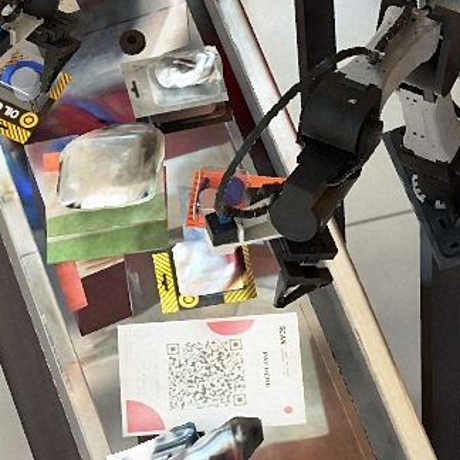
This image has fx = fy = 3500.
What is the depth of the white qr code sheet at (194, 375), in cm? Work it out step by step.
Real span ≈ 21.9 cm
Endpoints: (120, 381), (300, 368)
Span in the image = √((300 − 120)² + (381 − 368)²) = 180 px
Distance = focal length × real span / span in the image = 3500 × 21.9 / 180 = 425.8 cm
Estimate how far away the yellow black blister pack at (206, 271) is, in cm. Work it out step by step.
Real span ≈ 11.8 cm
Endpoints: (157, 280), (251, 264)
Span in the image = √((251 − 157)² + (280 − 264)²) = 95 px
Distance = focal length × real span / span in the image = 3500 × 11.8 / 95 = 434.7 cm
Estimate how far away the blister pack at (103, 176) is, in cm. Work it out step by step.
Real span ≈ 14.9 cm
Endpoints: (45, 186), (162, 168)
Span in the image = √((162 − 45)² + (186 − 168)²) = 118 px
Distance = focal length × real span / span in the image = 3500 × 14.9 / 118 = 441.9 cm
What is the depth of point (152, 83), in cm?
444.8
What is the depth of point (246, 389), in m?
4.242
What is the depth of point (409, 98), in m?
4.086
